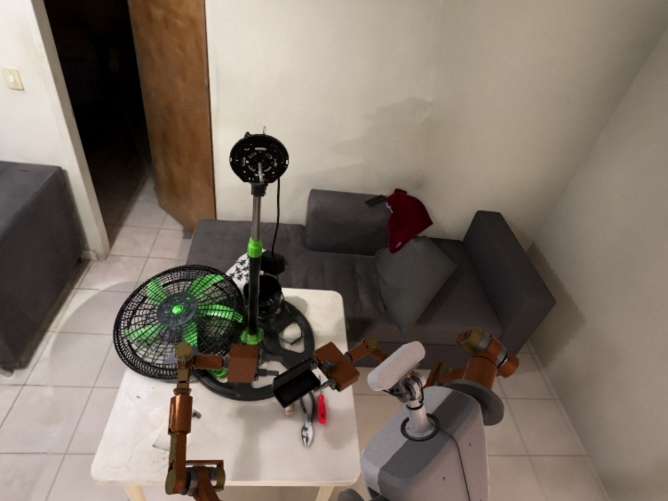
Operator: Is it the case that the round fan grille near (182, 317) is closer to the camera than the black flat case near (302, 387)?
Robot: no
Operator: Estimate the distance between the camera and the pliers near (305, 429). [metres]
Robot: roughly 1.41 m
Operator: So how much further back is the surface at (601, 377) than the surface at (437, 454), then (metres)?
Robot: roughly 1.46 m
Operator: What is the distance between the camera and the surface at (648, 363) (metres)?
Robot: roughly 2.04 m
